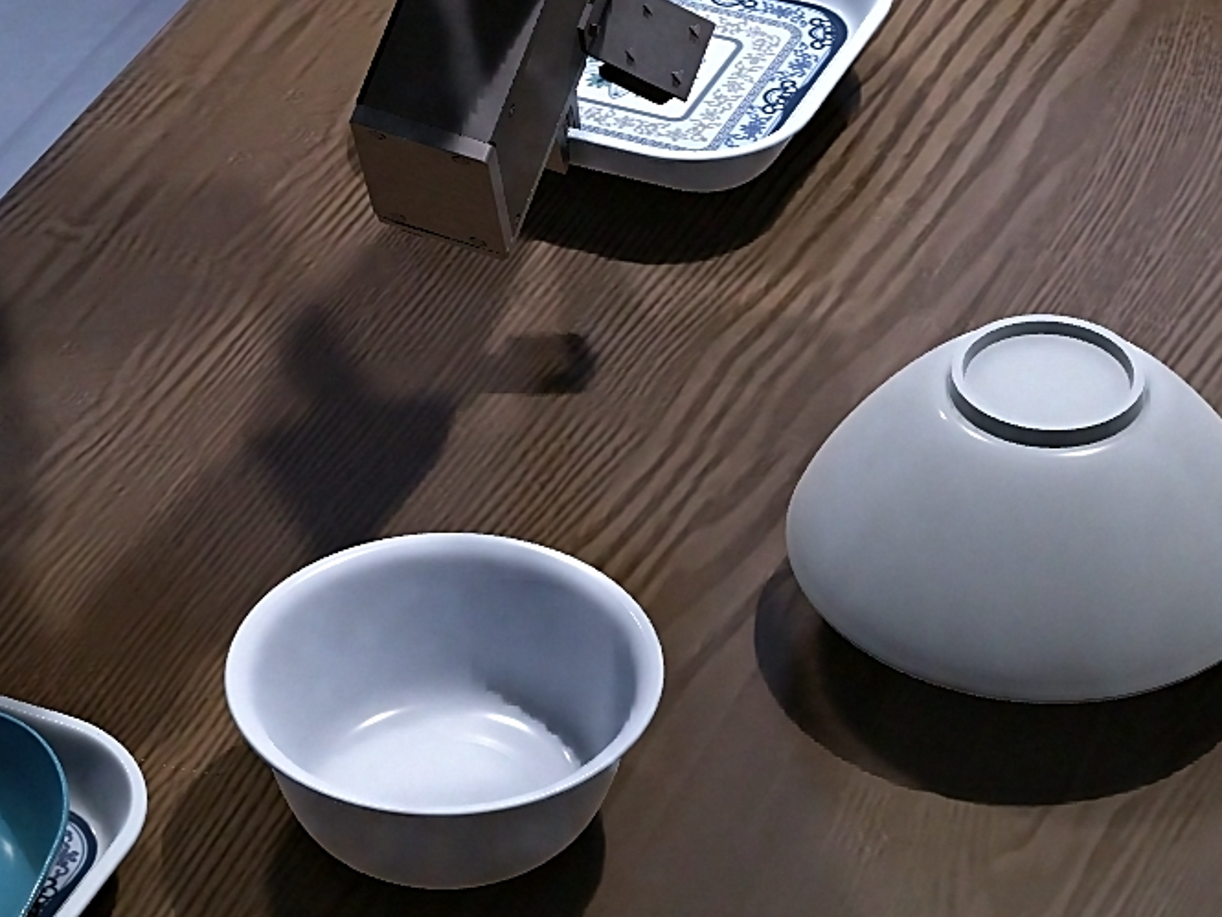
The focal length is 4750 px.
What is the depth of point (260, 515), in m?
1.426
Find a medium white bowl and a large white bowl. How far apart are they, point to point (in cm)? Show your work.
Medium white bowl: at (362, 699), depth ≈ 133.5 cm
Large white bowl: at (969, 482), depth ≈ 131.5 cm
Difference across the image ≈ 18.0 cm
Depth difference = 133.5 - 131.5 = 2.0 cm
Total distance = √(difference across the image² + depth difference²) = √(18.0² + 2.0²) = 18.1 cm
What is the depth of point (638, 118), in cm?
157.3
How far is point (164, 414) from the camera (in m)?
1.468
